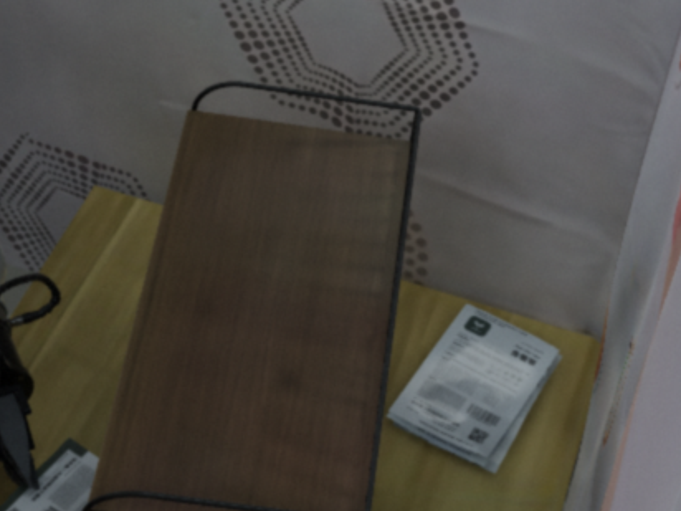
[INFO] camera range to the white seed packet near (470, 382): 5.8 ft
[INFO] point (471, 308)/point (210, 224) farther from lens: point (471, 308)
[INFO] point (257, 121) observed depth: 4.6 ft
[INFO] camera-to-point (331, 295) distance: 4.3 ft
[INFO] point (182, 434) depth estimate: 4.0 ft
